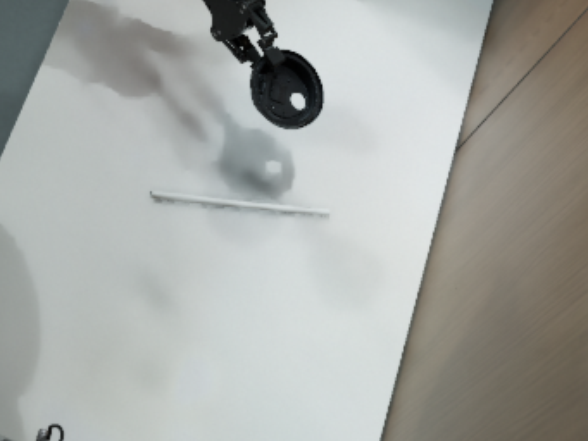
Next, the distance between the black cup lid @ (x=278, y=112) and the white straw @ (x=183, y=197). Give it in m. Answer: 0.15 metres
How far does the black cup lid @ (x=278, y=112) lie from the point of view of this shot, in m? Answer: 1.87 metres
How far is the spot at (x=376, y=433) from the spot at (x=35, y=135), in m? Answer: 0.50 metres
